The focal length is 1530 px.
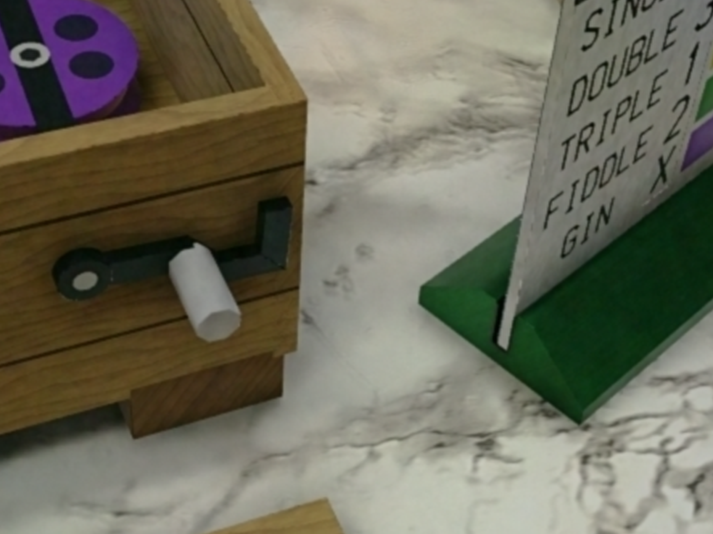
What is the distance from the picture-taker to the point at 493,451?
1.485 ft

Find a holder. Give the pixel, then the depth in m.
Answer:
(593,349), 0.461 m

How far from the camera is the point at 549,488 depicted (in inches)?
17.50

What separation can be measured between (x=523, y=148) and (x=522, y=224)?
0.119 meters

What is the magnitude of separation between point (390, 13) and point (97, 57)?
0.168 m

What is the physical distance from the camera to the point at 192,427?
45.3 centimetres

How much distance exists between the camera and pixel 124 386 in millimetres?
429

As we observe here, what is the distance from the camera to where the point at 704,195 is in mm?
497

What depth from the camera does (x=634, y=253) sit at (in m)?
0.477

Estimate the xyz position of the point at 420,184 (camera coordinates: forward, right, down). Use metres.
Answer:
(0.530, 0.022, -0.029)

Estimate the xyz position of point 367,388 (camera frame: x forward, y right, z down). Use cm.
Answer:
(46.7, 0.4, 3.7)

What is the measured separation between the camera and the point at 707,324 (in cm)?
49.3

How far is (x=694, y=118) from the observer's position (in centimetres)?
47.6

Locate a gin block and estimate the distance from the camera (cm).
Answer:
(0,55), 45.6 cm
